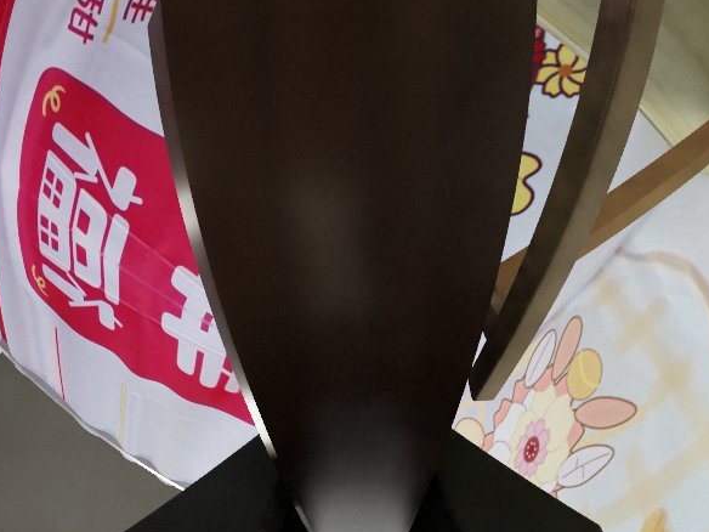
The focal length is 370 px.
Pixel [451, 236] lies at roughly 23 mm from the camera.
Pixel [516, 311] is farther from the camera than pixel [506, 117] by 127 mm.
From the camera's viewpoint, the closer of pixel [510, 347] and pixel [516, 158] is pixel [516, 158].
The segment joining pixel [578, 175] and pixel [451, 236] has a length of 106 mm.
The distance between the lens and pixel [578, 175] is 102 mm.
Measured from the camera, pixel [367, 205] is 22 mm away.
